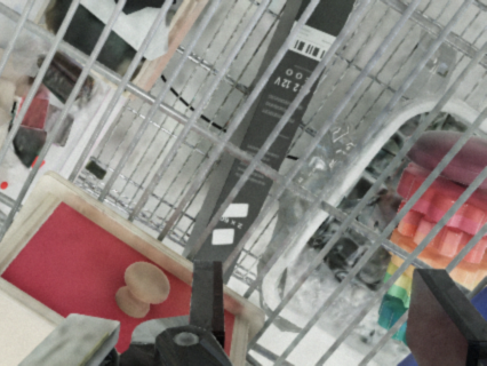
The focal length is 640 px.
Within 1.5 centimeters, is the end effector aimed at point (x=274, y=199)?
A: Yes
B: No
B
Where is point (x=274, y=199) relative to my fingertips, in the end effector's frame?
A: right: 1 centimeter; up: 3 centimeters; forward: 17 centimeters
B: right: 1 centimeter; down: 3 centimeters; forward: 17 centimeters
B
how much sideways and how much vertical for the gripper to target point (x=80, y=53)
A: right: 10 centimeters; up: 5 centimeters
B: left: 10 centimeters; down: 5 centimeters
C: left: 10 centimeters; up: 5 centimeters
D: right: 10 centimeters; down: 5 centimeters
C
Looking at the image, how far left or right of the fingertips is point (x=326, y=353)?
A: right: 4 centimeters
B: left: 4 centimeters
A
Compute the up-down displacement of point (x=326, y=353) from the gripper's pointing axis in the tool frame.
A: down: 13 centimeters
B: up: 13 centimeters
A
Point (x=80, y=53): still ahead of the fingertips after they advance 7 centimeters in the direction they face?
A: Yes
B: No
A
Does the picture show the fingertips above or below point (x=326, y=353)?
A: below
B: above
B
